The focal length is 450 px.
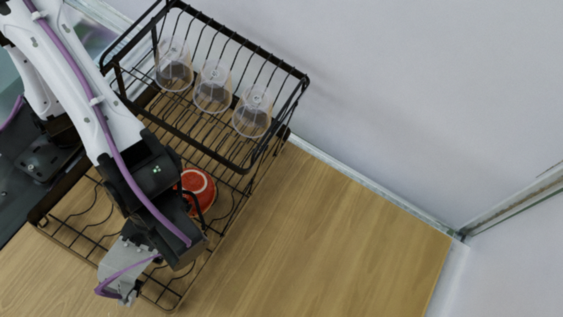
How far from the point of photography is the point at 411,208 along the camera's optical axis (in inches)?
37.95

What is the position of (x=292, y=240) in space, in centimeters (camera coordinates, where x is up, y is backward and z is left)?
(-15.8, -87.0, -2.2)

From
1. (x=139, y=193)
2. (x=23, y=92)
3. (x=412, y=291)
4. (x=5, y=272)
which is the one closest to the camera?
(x=139, y=193)

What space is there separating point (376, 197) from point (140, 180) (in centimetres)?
58.0

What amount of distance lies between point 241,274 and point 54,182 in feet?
1.25

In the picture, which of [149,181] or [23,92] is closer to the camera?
[149,181]

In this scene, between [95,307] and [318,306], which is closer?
[95,307]

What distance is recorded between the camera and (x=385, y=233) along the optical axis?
0.91 metres

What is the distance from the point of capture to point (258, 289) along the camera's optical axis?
0.82 meters

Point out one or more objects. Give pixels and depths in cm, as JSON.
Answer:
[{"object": "black wire dish rack", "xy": [281, 128], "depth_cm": 91.0}, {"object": "clear cup", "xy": [217, 72], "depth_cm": 68.3}]

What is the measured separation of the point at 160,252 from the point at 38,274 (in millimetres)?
349

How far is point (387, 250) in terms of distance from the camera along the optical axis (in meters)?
0.90

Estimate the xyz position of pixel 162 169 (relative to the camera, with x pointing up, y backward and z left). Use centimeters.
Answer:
(-1.2, -50.1, 13.2)

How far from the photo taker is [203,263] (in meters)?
0.82

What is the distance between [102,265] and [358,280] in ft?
1.55

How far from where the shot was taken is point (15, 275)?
2.469 feet

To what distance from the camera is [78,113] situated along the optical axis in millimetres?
465

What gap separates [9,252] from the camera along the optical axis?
0.77 metres
